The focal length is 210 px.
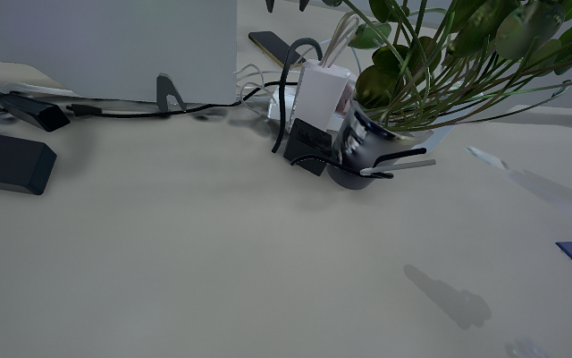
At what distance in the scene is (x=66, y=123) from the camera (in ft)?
0.964

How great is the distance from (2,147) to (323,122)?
401 millimetres

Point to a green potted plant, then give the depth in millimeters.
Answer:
(365, 121), 232 millimeters

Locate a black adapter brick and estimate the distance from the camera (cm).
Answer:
(317, 145), 30.1 cm

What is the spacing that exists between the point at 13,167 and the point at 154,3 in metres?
0.234

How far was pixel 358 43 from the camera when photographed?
0.275m

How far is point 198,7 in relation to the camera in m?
0.242

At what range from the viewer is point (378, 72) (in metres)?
0.217

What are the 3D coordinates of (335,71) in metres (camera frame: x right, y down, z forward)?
(0.069, -0.150, 0.293)

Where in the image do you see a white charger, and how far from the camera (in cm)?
(332,78), 29.0 cm

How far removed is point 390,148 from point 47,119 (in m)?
0.432

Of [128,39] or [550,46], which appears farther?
[128,39]

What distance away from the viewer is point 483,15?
132 mm

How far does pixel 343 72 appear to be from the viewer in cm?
29.5

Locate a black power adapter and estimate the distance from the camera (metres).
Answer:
[37, 112], 0.263 metres

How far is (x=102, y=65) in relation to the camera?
274 millimetres

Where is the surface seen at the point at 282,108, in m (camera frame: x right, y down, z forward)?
(-0.004, -0.098, 0.296)

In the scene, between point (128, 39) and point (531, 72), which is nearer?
point (531, 72)

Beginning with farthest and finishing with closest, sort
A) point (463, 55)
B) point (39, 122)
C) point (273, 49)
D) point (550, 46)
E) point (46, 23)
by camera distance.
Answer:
point (273, 49), point (39, 122), point (46, 23), point (550, 46), point (463, 55)

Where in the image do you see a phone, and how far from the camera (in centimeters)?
[271,43], 53.3 centimeters

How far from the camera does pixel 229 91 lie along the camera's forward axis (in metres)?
0.336

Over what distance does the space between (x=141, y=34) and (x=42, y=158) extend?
0.606 feet
